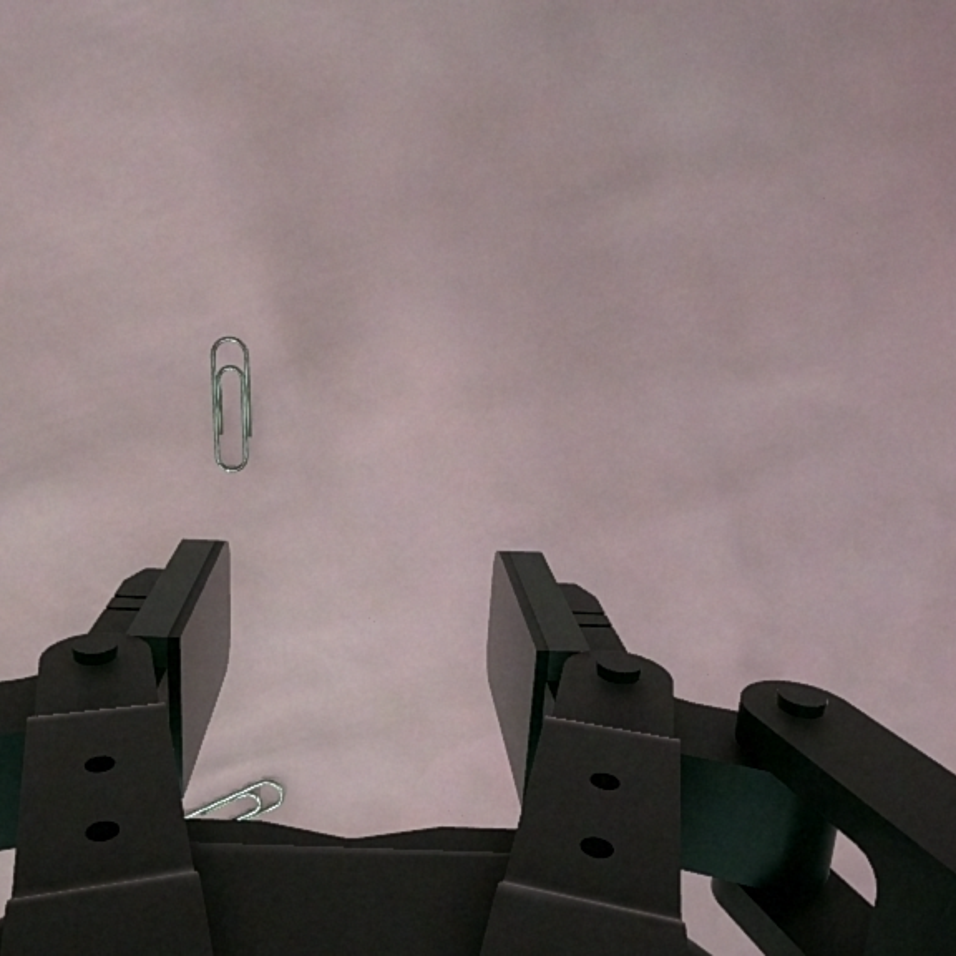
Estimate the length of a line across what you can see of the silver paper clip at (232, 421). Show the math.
Physical size ≈ 2.8 cm
Opposite edges: (229, 337), (234, 472)
Apparent size = √((234 − 229)² + (472 − 337)²) = 135 px
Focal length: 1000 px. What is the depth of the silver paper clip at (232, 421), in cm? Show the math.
Distance = focal length × physical size ÷ apparent size = 1000 × 2.8 ÷ 135 = 20.7 cm
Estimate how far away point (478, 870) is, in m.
0.080
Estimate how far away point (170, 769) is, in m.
0.081
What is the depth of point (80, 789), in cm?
7.8
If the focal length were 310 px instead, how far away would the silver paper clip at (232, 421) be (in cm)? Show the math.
Distance = focal length × physical size ÷ apparent size = 310 × 2.8 ÷ 135 = 6.4 cm
